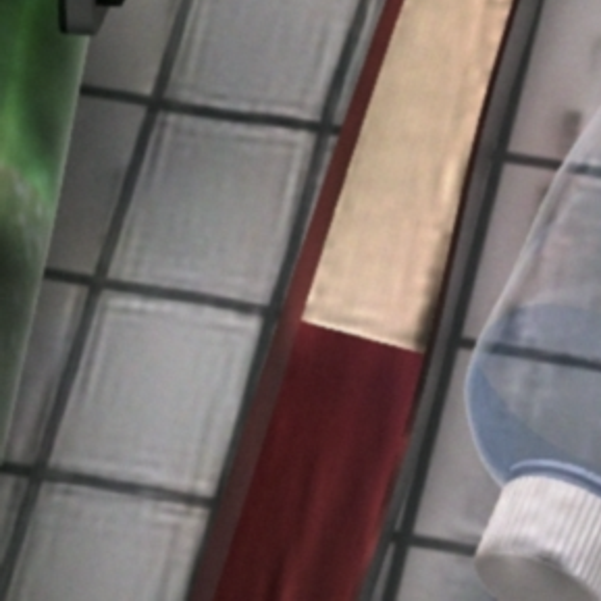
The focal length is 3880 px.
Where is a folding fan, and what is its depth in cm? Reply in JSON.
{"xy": [294, 520], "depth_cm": 76.6}
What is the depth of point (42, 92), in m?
0.780
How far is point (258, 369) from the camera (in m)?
0.802
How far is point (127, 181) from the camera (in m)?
0.828
